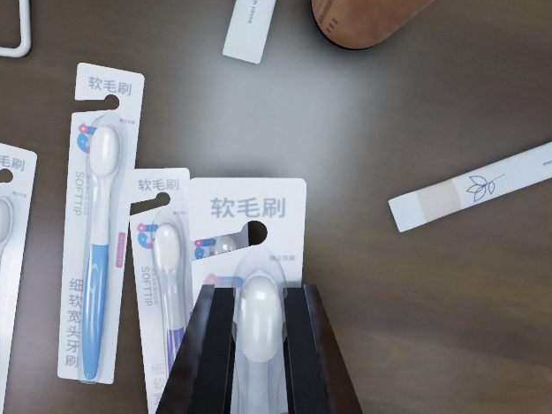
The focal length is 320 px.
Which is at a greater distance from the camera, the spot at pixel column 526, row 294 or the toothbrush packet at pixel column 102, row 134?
spot at pixel column 526, row 294
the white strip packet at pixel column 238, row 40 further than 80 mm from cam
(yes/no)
Yes
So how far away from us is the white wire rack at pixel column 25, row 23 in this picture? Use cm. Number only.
18.5
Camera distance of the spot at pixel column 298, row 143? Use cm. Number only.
21.5
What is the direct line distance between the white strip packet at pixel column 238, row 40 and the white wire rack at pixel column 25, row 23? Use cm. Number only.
12.6
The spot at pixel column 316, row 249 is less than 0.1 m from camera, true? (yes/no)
No
